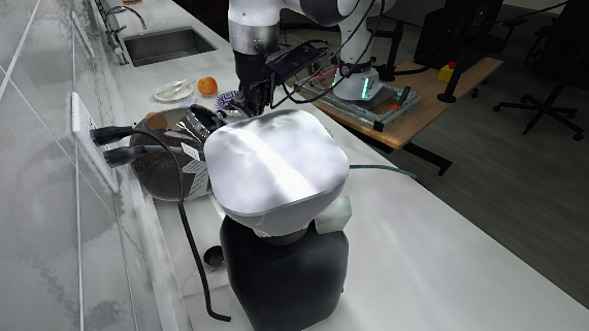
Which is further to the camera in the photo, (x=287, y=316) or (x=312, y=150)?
(x=287, y=316)

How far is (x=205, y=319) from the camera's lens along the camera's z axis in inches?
17.87

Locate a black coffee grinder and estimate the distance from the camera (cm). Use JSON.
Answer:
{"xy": [292, 244], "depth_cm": 29.8}

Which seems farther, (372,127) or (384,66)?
(384,66)

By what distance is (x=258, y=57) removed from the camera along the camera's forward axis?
463mm

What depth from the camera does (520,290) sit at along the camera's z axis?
1.617 feet

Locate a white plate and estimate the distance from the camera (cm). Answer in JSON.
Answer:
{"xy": [188, 91], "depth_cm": 103.9}

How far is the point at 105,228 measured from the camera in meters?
0.291

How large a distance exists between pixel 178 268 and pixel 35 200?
0.387 m

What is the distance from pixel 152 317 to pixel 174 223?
0.289m

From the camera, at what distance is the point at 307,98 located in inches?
46.54

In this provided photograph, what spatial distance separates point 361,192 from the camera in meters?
0.660

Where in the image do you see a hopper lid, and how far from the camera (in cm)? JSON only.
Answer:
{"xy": [244, 167], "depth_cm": 22.4}

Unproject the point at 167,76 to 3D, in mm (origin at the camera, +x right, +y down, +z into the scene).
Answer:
(-553, -387, 1140)

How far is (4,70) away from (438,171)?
7.064 feet

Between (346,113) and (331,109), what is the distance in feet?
0.232

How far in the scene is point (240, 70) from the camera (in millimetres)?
487

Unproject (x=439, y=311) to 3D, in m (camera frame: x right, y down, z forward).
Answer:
(0.246, 0.248, 0.466)

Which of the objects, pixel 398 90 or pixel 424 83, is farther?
pixel 424 83

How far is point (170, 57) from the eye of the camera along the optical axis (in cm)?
168.5
